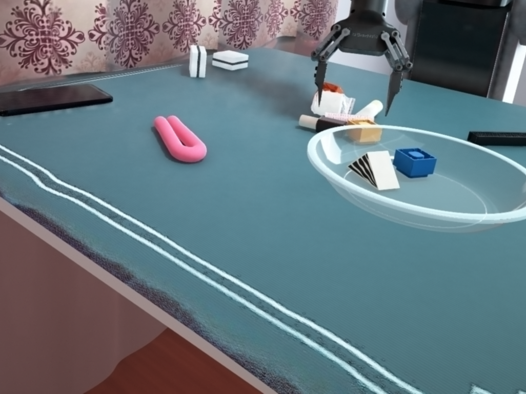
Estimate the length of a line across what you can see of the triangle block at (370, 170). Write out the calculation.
Physical size ≈ 4.2 cm
Opposite edges: (365, 152), (377, 189)
Size in pixels = √((377 − 365)² + (189 − 152)²) = 39 px
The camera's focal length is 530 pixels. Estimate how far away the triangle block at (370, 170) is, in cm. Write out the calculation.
Depth = focal length × physical size ÷ size in pixels = 530 × 4.2 ÷ 39 = 57.1 cm
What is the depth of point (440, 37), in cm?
103.1
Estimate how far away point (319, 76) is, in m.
0.726
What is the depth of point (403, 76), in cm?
112.5
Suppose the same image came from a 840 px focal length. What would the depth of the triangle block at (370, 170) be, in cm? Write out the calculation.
Depth = focal length × physical size ÷ size in pixels = 840 × 4.2 ÷ 39 = 90.5 cm
